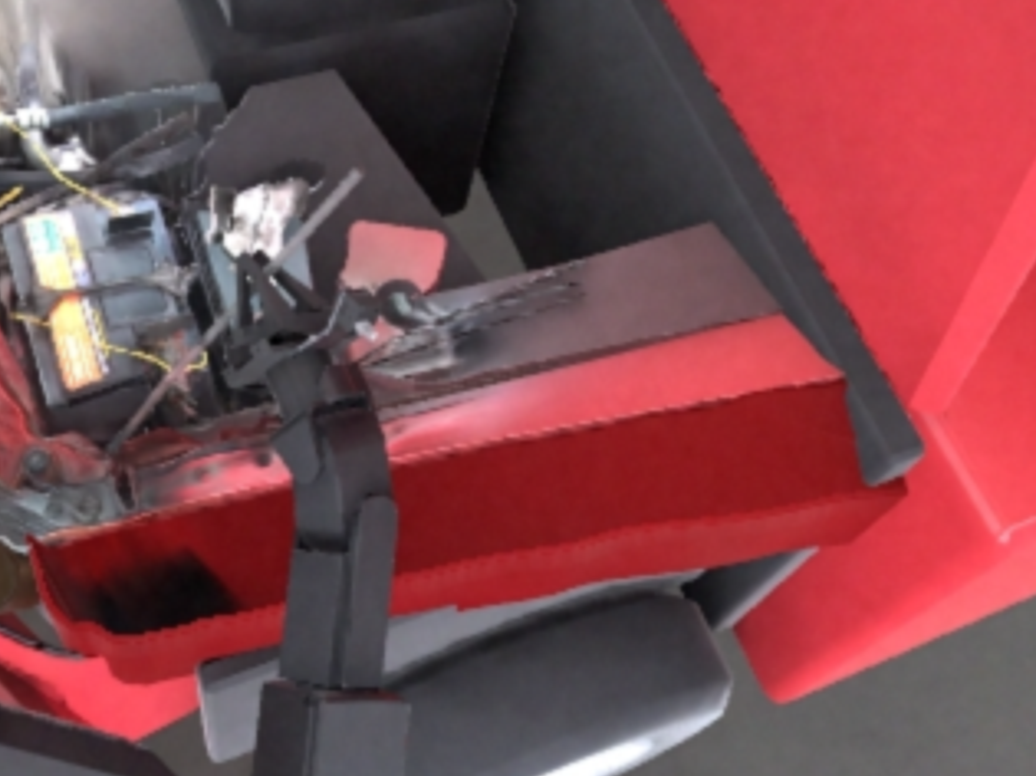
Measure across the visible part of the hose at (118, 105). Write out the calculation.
Physical size ~ 21.1 cm
Endpoints: (46, 118), (220, 89)
Size in pixels = sqrt((220 - 46)**2 + (118 - 89)**2) = 176 px
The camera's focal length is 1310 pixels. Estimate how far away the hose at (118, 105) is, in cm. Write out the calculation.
Depth = focal length * physical size / size in pixels = 1310 * 21.1 / 176 = 157.1 cm
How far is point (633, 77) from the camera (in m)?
1.659
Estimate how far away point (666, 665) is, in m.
1.657
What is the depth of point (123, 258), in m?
1.451
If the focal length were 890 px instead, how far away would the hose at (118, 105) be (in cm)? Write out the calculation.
Depth = focal length * physical size / size in pixels = 890 * 21.1 / 176 = 106.7 cm
